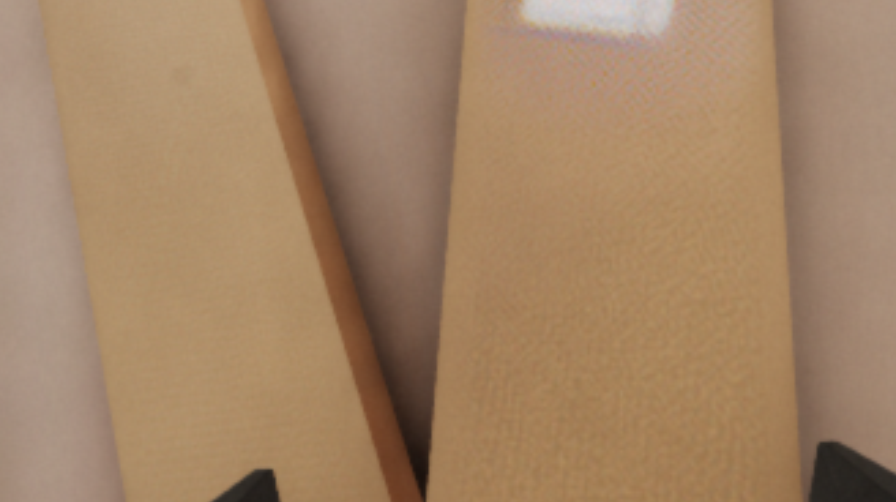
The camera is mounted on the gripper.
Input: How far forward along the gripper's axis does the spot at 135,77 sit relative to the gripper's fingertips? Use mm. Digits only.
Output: 135
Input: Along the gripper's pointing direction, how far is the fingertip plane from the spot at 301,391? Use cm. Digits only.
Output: 6.4
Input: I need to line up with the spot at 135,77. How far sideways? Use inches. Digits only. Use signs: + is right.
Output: -5.3
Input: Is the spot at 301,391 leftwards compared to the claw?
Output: Yes
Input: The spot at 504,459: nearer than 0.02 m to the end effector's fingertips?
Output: No
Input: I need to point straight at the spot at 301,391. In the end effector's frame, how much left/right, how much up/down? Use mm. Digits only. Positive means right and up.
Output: [-64, -31]
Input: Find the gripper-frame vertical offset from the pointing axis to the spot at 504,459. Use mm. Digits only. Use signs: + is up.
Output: -25
